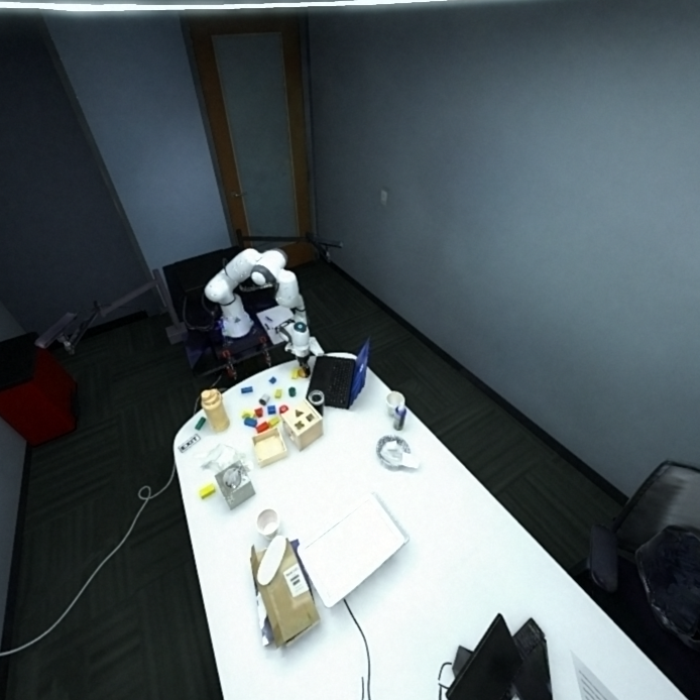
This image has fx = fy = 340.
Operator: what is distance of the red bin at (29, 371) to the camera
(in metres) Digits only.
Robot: 2.03
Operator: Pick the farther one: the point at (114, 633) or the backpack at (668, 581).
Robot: point at (114, 633)
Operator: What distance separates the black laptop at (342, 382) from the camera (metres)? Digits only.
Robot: 1.92
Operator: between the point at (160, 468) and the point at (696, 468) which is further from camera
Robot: point at (160, 468)
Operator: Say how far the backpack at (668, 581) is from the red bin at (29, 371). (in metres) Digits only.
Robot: 3.25
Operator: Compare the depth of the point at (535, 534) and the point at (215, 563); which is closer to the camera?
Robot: point at (215, 563)
